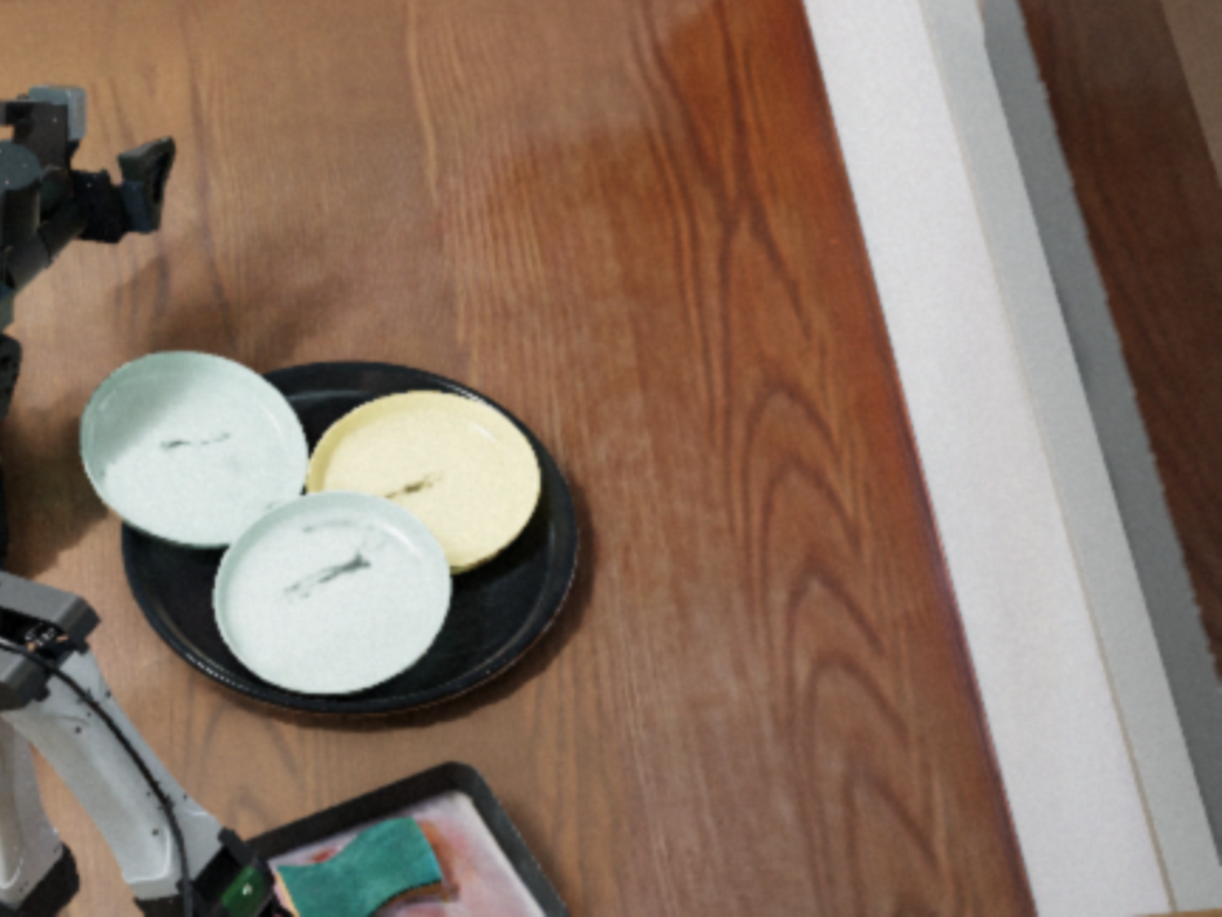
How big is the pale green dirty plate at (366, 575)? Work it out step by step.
Physical span: about 18.4 cm
Edges: (214, 592), (449, 592)
Apparent span = 449 - 214 = 235 px
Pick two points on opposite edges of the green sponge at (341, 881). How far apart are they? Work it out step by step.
Physical span: about 11.9 cm
Edges: (286, 902), (432, 849)
Apparent span = sqrt((432 - 286)^2 + (902 - 849)^2) = 155 px
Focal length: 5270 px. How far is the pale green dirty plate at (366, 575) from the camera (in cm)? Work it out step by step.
Depth = focal length * physical span / apparent span = 5270 * 18.4 / 235 = 412.6 cm
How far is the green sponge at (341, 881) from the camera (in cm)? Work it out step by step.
Depth = focal length * physical span / apparent span = 5270 * 11.9 / 155 = 404.6 cm
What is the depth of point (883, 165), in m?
4.308
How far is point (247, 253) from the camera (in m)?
4.412
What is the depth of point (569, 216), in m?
4.440
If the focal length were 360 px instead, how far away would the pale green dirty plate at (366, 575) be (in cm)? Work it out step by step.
Depth = focal length * physical span / apparent span = 360 * 18.4 / 235 = 28.2 cm
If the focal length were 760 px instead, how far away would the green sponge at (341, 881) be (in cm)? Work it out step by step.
Depth = focal length * physical span / apparent span = 760 * 11.9 / 155 = 58.3 cm
